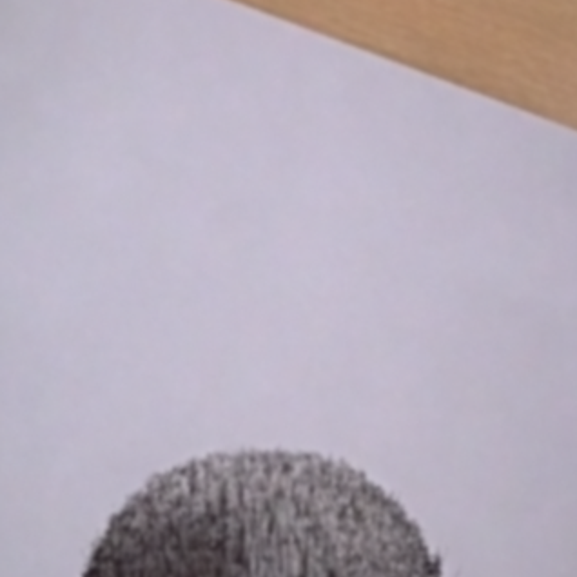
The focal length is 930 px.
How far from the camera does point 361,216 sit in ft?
0.90

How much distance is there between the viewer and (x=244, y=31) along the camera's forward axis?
0.29 meters

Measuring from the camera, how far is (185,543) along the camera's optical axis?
7.9 cm

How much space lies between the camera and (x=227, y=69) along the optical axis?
28.4 cm

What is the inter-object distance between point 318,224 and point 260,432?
0.07 metres

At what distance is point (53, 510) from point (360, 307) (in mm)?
101

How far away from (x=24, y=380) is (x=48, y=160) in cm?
6.4

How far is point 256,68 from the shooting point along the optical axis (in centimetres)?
28.7

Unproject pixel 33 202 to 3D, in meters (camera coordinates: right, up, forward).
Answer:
(-0.070, 0.024, 0.252)

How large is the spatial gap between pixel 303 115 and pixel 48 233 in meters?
0.09

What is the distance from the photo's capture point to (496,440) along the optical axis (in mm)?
259

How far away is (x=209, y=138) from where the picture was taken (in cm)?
27.3

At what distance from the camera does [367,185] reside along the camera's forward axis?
280 millimetres

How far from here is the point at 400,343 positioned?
0.26 metres

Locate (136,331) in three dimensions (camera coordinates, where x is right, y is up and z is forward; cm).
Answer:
(-4.0, -1.1, 24.5)

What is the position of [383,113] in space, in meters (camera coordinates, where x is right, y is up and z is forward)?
(0.029, 0.054, 0.292)
